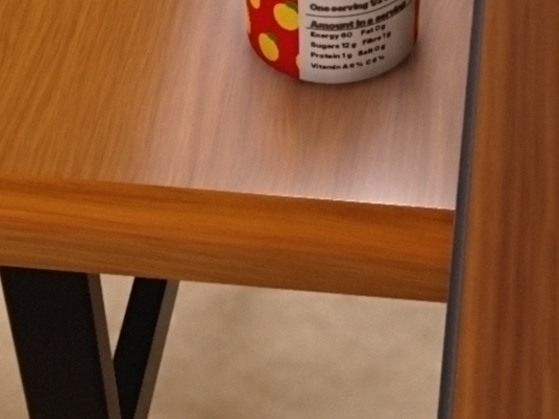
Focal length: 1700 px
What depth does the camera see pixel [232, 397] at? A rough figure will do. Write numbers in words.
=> One hundred thirty centimetres.
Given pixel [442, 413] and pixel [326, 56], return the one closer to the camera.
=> Pixel [442, 413].
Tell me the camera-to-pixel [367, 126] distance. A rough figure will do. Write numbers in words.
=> Fifty-seven centimetres.
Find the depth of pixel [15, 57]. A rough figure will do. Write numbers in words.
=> Sixty centimetres.
